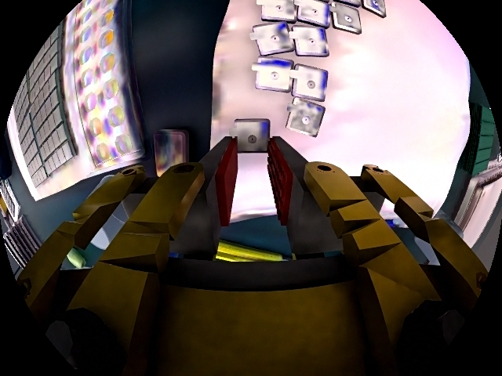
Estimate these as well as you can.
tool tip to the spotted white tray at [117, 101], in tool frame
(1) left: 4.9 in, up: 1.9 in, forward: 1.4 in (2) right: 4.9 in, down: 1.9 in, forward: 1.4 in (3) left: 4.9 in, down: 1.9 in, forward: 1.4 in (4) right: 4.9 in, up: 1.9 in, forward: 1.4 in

1

